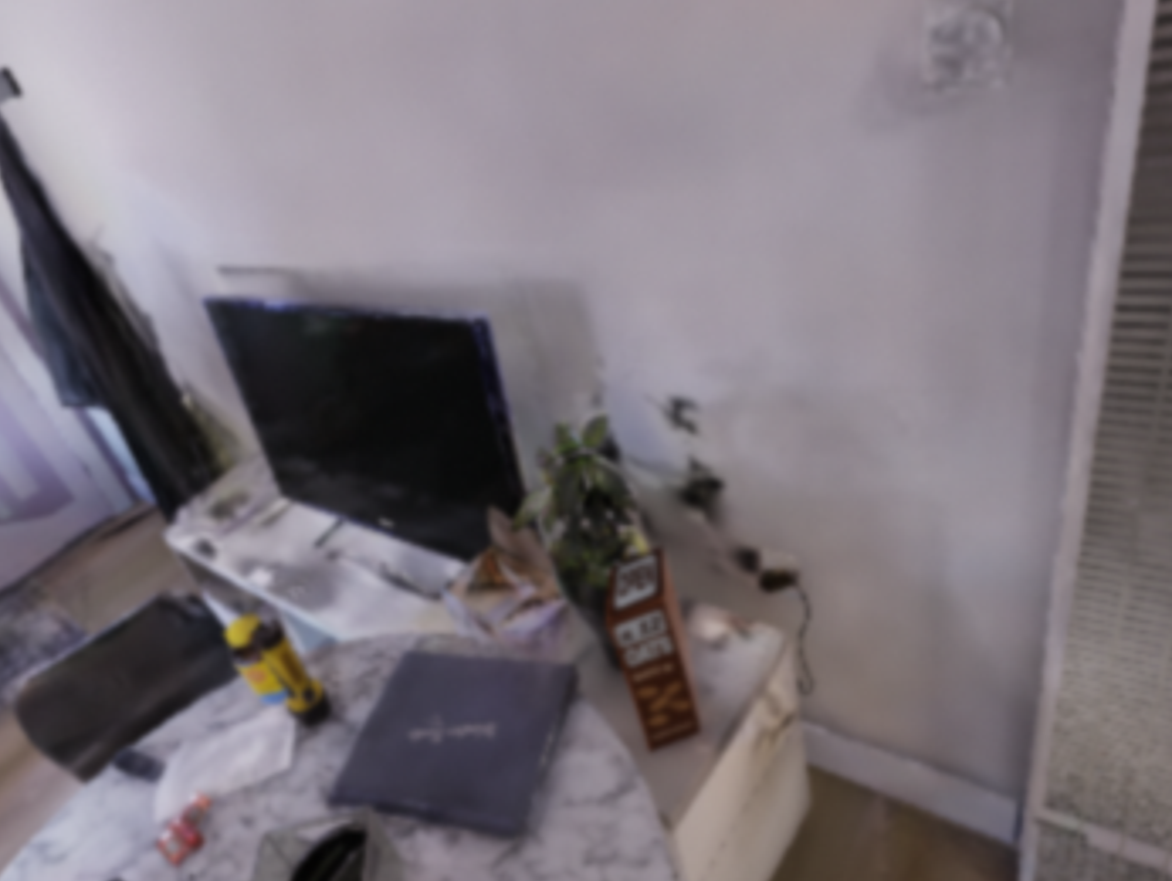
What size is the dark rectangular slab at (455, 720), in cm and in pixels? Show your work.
Actual span ≈ 27.7 cm
Edges: (435, 826), (469, 654)
Apparent span = √((469 − 435)² + (826 − 654)²) = 175 px
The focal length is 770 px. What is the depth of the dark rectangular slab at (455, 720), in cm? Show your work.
Distance = focal length × actual span / apparent span = 770 × 27.7 / 175 = 121.9 cm
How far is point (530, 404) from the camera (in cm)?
168.8
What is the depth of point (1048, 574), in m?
1.184
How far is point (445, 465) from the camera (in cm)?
155.6
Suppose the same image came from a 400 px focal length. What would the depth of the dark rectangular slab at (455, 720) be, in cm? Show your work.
Distance = focal length × actual span / apparent span = 400 × 27.7 / 175 = 63.3 cm
